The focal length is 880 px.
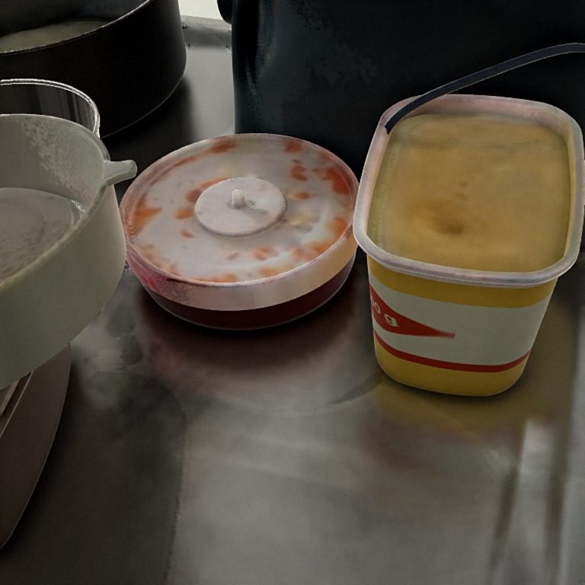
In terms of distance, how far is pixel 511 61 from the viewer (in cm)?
37.9

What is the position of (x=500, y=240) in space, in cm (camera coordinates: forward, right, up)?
(35.0, 8.3, 2.1)

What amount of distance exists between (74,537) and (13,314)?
12.3 centimetres

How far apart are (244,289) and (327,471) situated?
0.089 meters

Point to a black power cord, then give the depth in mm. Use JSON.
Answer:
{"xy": [433, 93], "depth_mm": 380}

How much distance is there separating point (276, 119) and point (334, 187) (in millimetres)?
56

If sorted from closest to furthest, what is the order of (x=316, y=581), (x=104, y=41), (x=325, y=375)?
(x=316, y=581) → (x=325, y=375) → (x=104, y=41)

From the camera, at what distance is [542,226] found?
0.353 m

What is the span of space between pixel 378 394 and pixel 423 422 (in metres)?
0.024

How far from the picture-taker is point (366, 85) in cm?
43.8

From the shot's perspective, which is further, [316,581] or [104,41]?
[104,41]

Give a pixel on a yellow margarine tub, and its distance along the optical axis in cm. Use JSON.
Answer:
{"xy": [452, 231], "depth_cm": 35.9}

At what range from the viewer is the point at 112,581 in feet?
1.090

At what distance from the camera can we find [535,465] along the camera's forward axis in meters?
0.358

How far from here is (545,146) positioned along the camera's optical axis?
0.390 meters

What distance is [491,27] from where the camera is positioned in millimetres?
402

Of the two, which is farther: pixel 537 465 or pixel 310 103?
pixel 310 103

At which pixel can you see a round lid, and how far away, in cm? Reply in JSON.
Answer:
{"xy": [298, 247], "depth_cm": 41.3}

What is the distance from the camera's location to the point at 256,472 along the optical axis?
36.5 cm

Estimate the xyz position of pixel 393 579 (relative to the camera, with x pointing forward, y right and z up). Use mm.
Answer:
(329, 38, -107)
